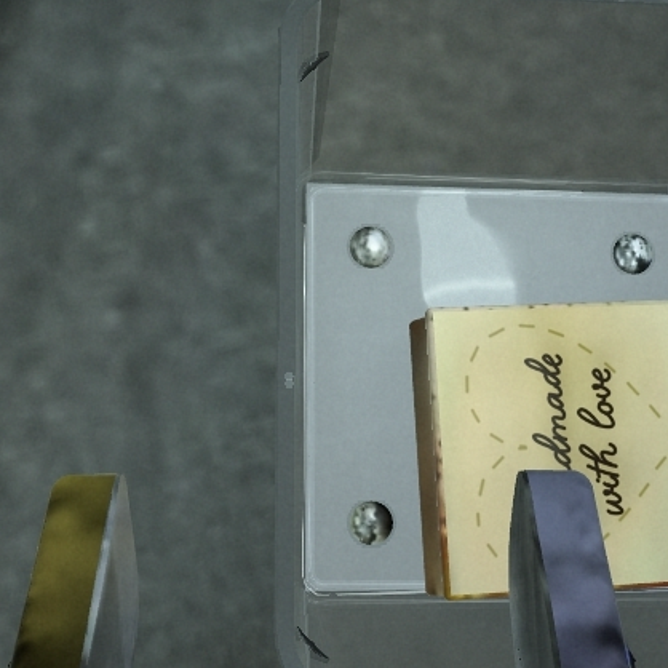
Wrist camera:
Question: Is the spot at pixel (152, 242) left or right of the robot hand?
Answer: Left.

Question: How much do the fingers need to go left or right to get in line with the spot at pixel (195, 580), in centimetres?
Answer: 2.5 centimeters to the left.

Question: gripper pushed 4.7 centimeters where it points... still short of the spot at pixel (152, 242)? (Y/N)
Answer: Y.

Question: What's the depth of the spot at pixel (195, 580) in this frame, in centimetres?
Answer: ~25.5 centimeters.

